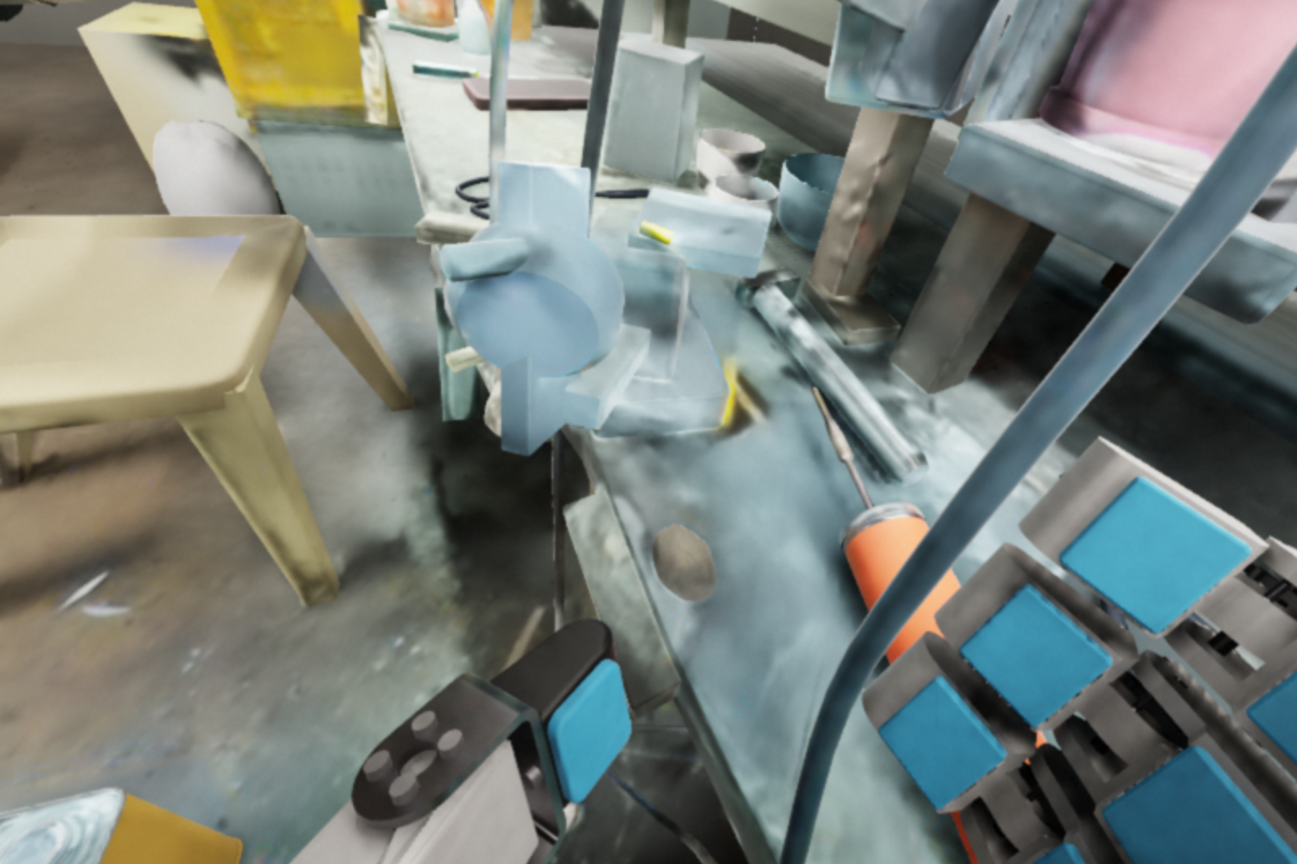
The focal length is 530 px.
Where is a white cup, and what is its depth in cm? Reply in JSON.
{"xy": [742, 158], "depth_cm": 49.8}
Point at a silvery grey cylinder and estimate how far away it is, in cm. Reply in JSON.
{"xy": [886, 445], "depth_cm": 27.9}
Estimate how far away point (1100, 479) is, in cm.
10.0
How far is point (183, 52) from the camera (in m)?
1.285
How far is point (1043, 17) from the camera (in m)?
0.186
